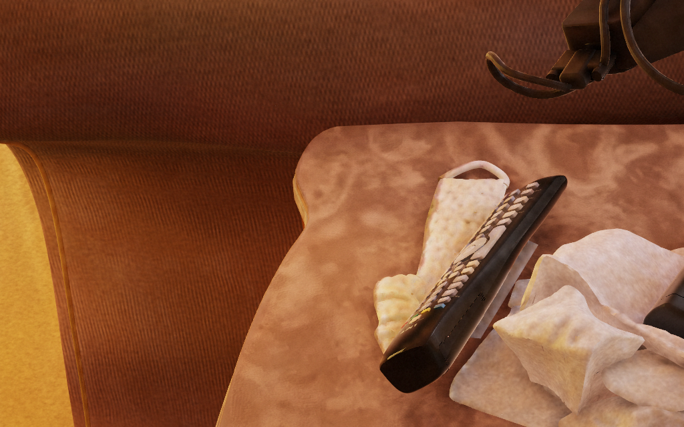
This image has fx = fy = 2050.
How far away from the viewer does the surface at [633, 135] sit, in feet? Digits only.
4.6
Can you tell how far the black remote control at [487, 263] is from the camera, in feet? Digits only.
3.9
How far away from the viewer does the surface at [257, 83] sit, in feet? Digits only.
4.7
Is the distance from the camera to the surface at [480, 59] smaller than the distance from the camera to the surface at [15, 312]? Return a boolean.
True
